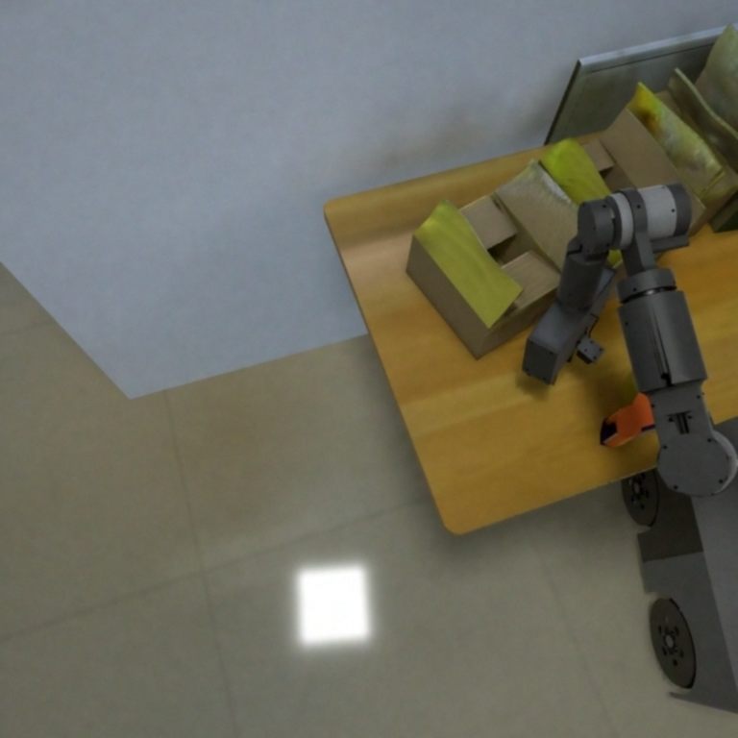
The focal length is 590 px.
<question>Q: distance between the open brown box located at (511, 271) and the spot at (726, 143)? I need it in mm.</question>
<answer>386</answer>
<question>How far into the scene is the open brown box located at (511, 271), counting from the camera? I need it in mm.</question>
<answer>875</answer>
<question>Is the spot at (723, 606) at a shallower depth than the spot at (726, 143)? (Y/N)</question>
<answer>N.</answer>
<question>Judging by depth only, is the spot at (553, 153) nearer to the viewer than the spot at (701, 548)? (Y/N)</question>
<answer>Y.</answer>
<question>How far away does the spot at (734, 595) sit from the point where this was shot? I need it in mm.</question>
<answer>1142</answer>
